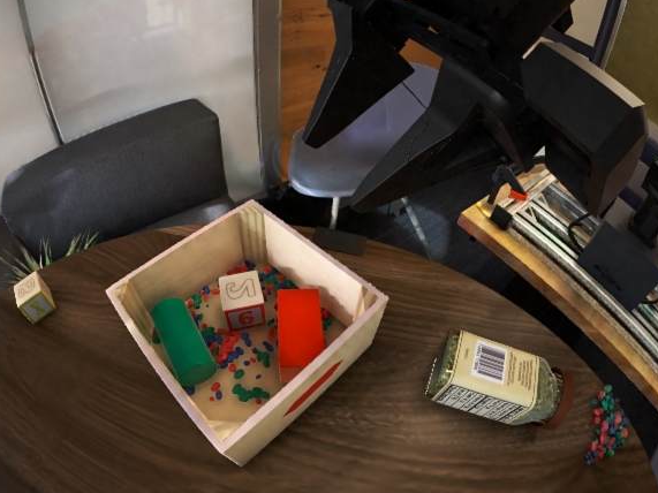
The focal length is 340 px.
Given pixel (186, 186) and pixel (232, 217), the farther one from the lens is pixel (186, 186).
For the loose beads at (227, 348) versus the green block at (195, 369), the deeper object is the loose beads.
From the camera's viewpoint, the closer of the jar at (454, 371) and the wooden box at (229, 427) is the wooden box.
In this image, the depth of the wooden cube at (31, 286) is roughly 22 cm.
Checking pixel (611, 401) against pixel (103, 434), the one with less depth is pixel (103, 434).
